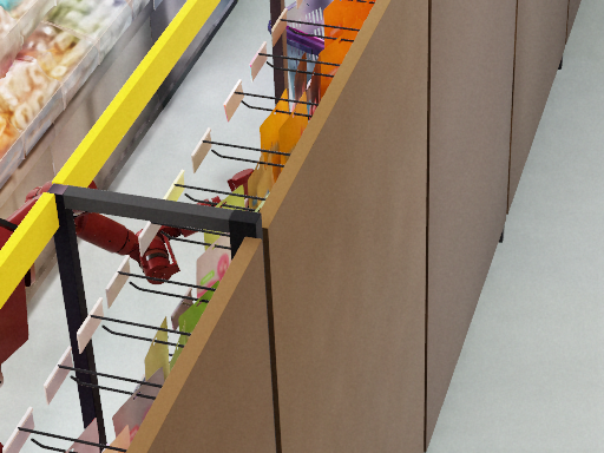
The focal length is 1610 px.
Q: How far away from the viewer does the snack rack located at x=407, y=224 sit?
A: 3.81 m.
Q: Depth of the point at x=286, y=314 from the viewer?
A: 2.86 m.
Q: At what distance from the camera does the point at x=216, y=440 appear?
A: 2.56 m.
